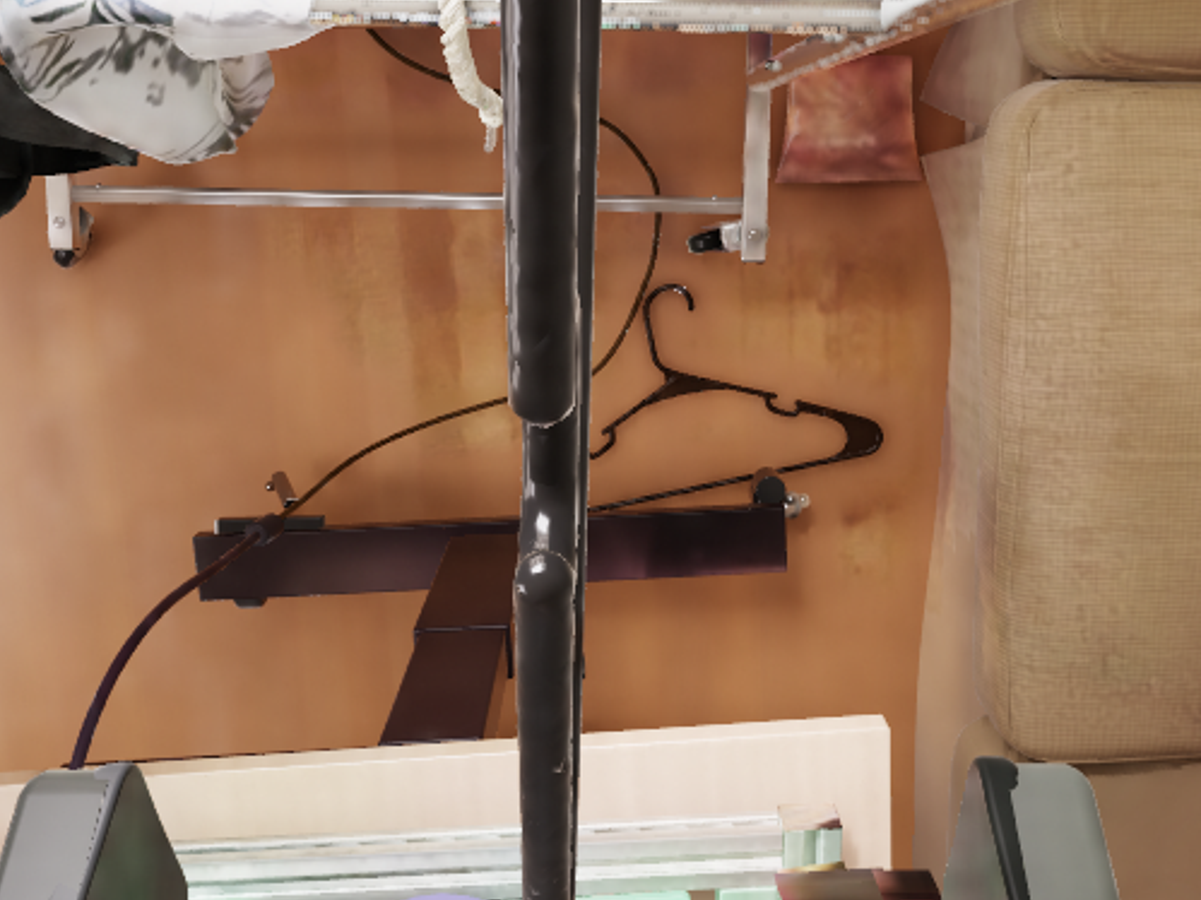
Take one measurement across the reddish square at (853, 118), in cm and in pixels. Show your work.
Physical size ≈ 13.1 cm
Edge pixels: (787, 120), (912, 117)
Apparent size = √((912 - 787)² + (120 - 117)²) = 125 px
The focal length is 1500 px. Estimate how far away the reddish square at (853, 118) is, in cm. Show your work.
Distance = focal length × physical size / apparent size = 1500 × 13.1 / 125 = 157.2 cm
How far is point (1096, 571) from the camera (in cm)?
122.3
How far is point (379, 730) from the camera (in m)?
1.762
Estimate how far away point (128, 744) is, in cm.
176.4
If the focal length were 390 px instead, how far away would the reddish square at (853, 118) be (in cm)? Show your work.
Distance = focal length × physical size / apparent size = 390 × 13.1 / 125 = 40.9 cm
